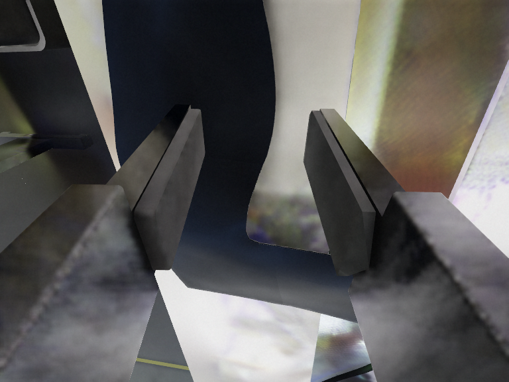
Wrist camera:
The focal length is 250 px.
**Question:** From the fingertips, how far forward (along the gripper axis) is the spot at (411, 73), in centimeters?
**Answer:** 3.7

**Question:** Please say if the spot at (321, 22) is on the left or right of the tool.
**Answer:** right

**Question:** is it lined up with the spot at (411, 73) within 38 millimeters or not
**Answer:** No.

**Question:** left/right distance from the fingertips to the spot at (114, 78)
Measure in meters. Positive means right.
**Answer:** -0.051

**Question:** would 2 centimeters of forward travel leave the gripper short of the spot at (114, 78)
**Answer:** Yes.

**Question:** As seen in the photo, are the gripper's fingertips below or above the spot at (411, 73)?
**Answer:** Below.

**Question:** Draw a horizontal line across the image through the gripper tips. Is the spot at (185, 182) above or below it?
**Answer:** Below.

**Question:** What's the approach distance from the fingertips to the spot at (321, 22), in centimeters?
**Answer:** 4.7

